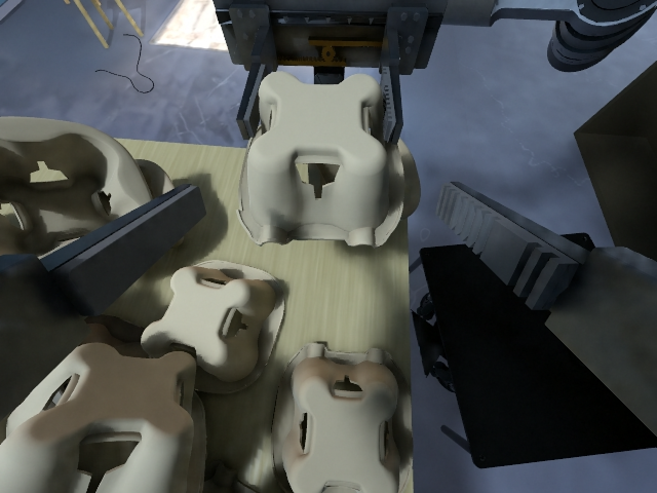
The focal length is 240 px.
Input: How do the beige pulp cup carrier at (x=340, y=415) and the spot at (x=276, y=253) compare, which is closer to the camera? Tell me briefly.
Output: the beige pulp cup carrier at (x=340, y=415)
Input: Of the spot at (x=176, y=288) and the spot at (x=112, y=476), which sits deeper in the scene? Answer in a sentence.
Output: It's the spot at (x=176, y=288).
Input: Please estimate how far the spot at (x=112, y=476) lies from the beige pulp cup carrier at (x=340, y=415). Tell me briefly.
Output: ~4.4in
Input: what is distance between the spot at (x=610, y=396) and the spot at (x=331, y=382)
Tell me briefly.
Output: approx 31.0in
Input: camera to the spot at (x=331, y=382) distance pls
Answer in a sentence.
Output: It's roughly 6.6in from the lens.
Input: Which lies at a shorter distance from the camera: the spot at (x=28, y=430) or the spot at (x=346, y=298)? Answer in a sentence.
Output: The spot at (x=28, y=430) is nearer the lens.
Input: Now find how far the spot at (x=276, y=253) is from the spot at (x=176, y=288). Tell me briefly.
Output: About 3.6in, straight-line.
